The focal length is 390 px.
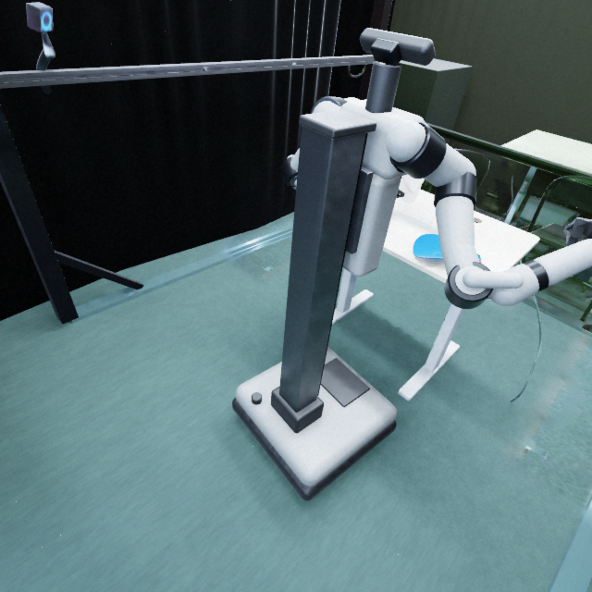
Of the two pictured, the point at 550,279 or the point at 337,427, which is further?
the point at 337,427

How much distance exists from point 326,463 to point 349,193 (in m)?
0.906

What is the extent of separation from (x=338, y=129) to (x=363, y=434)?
106.4 cm

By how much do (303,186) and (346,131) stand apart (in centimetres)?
16.0

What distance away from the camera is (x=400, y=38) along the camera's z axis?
0.779 meters

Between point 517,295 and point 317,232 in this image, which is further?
point 317,232

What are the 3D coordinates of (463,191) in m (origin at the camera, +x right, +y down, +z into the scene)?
(0.359, -0.223, 0.833)

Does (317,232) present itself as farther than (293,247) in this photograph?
No

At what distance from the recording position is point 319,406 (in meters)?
1.383

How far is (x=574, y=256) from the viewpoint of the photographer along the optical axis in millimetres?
759

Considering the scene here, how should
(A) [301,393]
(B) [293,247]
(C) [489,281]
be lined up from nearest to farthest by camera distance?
(C) [489,281]
(B) [293,247]
(A) [301,393]

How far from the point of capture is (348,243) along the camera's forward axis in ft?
3.324

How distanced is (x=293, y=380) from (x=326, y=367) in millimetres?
373

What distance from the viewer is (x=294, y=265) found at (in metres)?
1.032

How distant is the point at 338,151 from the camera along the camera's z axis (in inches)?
31.23

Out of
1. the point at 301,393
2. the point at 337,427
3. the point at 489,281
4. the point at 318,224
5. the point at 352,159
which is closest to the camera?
the point at 489,281

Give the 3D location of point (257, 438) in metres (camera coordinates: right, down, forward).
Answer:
(-0.146, 0.545, 1.484)

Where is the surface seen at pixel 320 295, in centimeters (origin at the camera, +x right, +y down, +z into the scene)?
(6.6, -0.1, 104.3)

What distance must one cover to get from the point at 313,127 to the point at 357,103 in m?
0.186

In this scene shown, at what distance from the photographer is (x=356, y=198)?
0.934 metres

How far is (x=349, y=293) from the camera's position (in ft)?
6.911

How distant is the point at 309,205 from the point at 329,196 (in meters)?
0.063

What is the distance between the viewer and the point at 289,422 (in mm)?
1378
